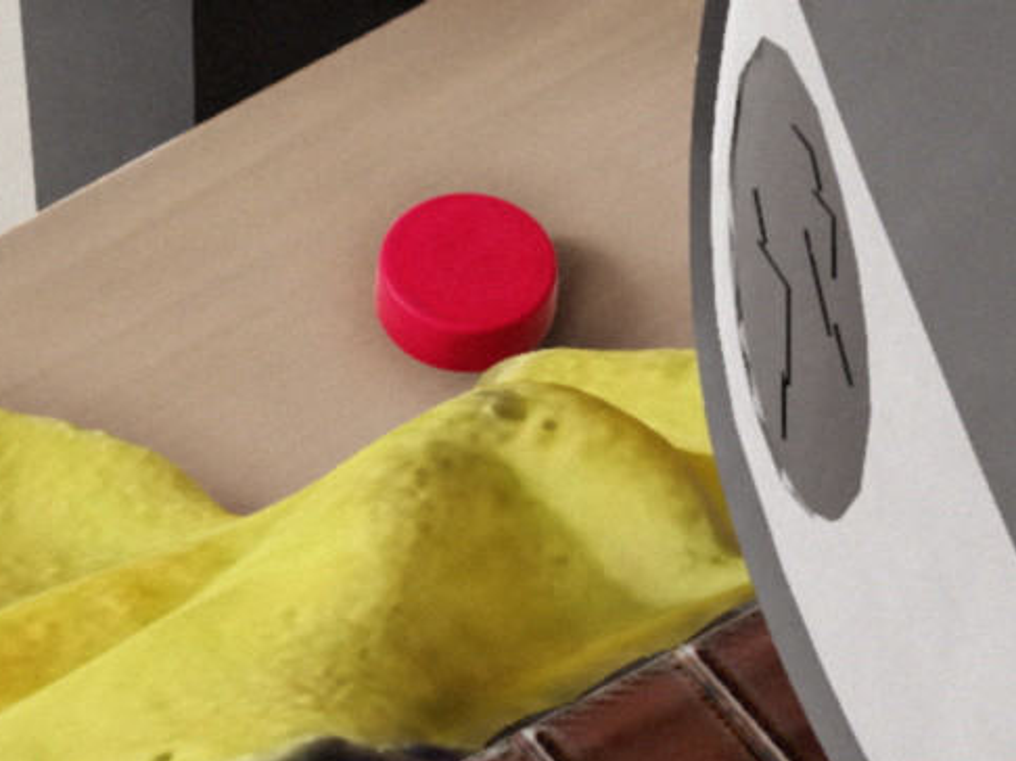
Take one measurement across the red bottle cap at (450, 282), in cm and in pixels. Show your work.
Physical size ≈ 2.9 cm
Edge pixels: (376, 282), (557, 282)
Size in the image = 557 - 376 = 181 px
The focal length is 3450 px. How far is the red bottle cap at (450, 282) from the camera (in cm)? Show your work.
Depth = focal length * physical size / size in the image = 3450 * 2.9 / 181 = 55.3 cm
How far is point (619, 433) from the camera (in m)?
0.47
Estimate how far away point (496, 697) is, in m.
0.43
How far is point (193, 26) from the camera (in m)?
1.12
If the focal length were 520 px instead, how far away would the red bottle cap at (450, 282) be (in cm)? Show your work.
Depth = focal length * physical size / size in the image = 520 * 2.9 / 181 = 8.3 cm
